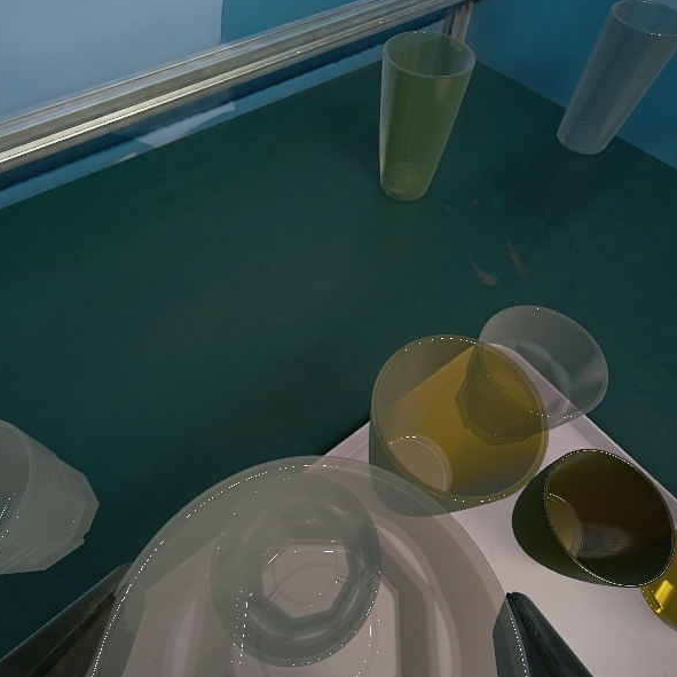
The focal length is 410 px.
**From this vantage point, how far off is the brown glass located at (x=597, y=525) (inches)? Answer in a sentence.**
The distance between the lens and the brown glass located at (x=597, y=525) is 10.7 in.

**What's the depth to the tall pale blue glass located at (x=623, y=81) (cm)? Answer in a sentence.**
The tall pale blue glass located at (x=623, y=81) appears at a camera distance of 44.6 cm.

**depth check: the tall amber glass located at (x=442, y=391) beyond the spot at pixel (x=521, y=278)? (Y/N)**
N.

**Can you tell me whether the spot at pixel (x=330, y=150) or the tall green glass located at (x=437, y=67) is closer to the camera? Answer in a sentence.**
Of the two, the spot at pixel (x=330, y=150) and the tall green glass located at (x=437, y=67), the one nearest the camera is the tall green glass located at (x=437, y=67).

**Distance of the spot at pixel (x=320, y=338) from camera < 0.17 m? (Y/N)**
N.

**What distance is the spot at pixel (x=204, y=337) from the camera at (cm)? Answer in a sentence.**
From the viewpoint of this photo, the spot at pixel (x=204, y=337) is 37.1 cm away.

